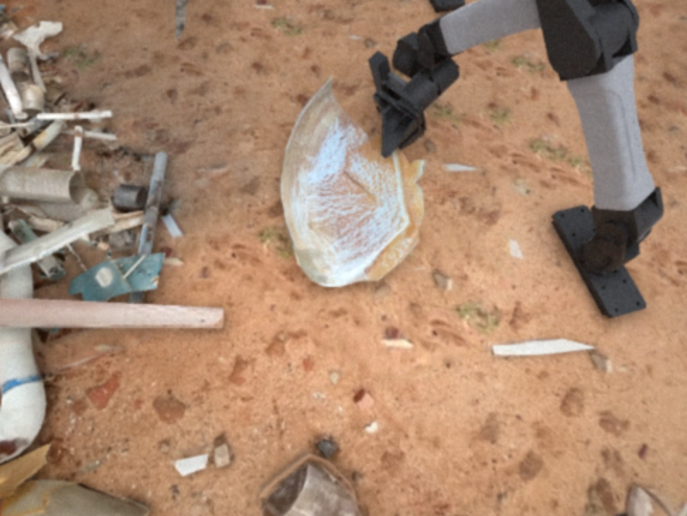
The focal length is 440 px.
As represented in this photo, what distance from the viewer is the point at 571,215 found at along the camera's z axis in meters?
0.766

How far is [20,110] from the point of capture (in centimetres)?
79.5

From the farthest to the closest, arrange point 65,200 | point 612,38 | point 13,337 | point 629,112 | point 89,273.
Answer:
point 65,200 → point 89,273 → point 13,337 → point 629,112 → point 612,38

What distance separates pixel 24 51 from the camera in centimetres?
85.0

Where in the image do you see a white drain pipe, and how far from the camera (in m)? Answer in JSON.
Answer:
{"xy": [17, 351], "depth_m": 0.598}

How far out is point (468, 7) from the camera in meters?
0.640

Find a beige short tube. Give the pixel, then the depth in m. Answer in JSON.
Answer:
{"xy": [27, 187], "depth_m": 0.699}

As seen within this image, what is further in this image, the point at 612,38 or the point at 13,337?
the point at 13,337

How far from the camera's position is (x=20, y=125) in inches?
30.39

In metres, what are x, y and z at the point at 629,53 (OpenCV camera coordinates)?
(0.352, -0.252, 0.536)

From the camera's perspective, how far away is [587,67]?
0.520 meters

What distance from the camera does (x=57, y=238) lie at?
1.930ft

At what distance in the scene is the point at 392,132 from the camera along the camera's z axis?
2.475 ft

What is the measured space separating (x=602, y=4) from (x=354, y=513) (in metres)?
0.692

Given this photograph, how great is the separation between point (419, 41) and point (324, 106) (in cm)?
19.2

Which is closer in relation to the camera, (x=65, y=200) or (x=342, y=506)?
(x=342, y=506)

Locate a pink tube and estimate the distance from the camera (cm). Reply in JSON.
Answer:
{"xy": [60, 317], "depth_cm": 58.9}

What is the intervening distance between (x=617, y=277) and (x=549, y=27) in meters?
0.418

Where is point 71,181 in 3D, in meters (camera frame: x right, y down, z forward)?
(-0.462, -0.130, 0.743)
